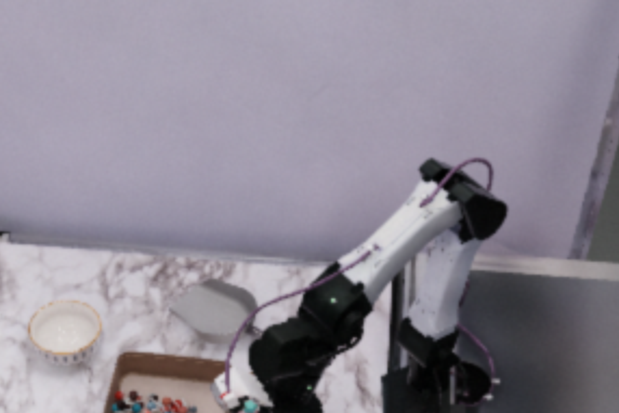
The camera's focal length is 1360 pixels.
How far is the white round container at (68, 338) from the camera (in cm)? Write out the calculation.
Physical size ≈ 11.2 cm
Edges: (28, 331), (99, 331)
Size in the image = 99 − 28 = 71 px
Distance from the camera = focal length × physical size / size in the image = 1360 × 11.2 / 71 = 214.5 cm
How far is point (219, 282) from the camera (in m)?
2.27
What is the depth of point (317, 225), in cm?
235.6
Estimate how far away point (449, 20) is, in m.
2.03
